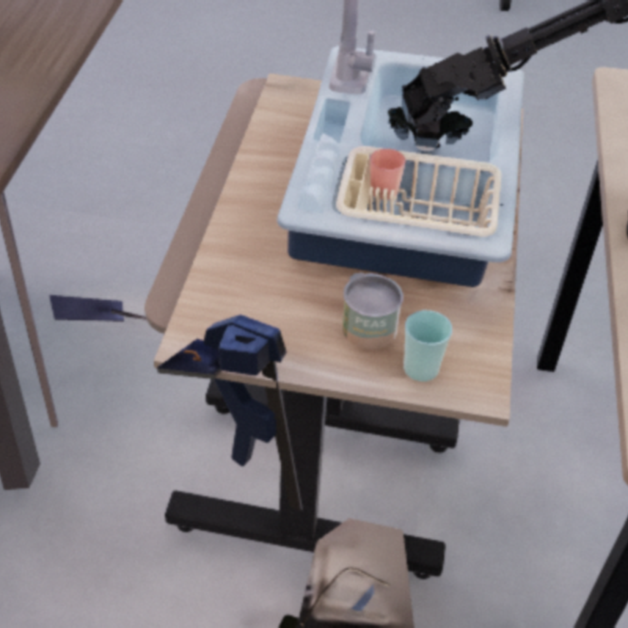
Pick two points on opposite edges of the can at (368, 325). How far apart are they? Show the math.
Actual size ≈ 6.1 cm
Opposite edges: (342, 322), (397, 330)
Size in pixels = √((397 - 342)² + (330 - 322)²) = 56 px
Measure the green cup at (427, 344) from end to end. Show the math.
Actual size ≈ 7.7 cm
Opposite edges: (426, 381), (429, 310)
Size in pixels = √((429 - 426)² + (381 - 310)²) = 71 px
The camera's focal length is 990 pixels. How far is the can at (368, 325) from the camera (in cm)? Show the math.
Depth = focal length × actual size / size in pixels = 990 × 6.1 / 56 = 107.8 cm
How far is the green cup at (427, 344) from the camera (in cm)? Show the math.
Depth = focal length × actual size / size in pixels = 990 × 7.7 / 71 = 107.4 cm
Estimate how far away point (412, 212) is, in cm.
122.8
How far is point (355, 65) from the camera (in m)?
1.304
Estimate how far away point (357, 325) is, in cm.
109.9
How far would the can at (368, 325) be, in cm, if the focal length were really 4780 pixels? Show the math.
Depth = focal length × actual size / size in pixels = 4780 × 6.1 / 56 = 520.7 cm
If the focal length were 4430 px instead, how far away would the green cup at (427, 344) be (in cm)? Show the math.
Depth = focal length × actual size / size in pixels = 4430 × 7.7 / 71 = 480.4 cm
